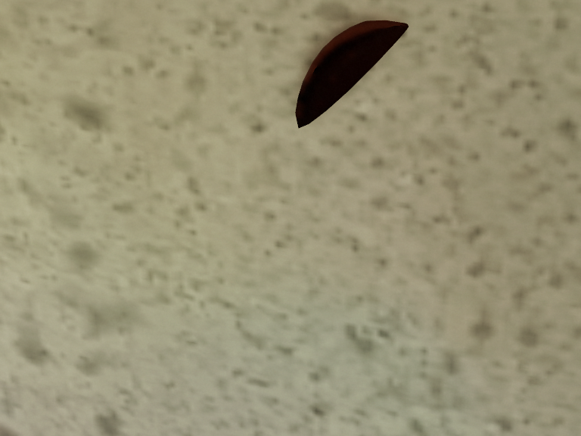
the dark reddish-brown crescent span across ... 15 millimetres
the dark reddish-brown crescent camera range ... 394 millimetres
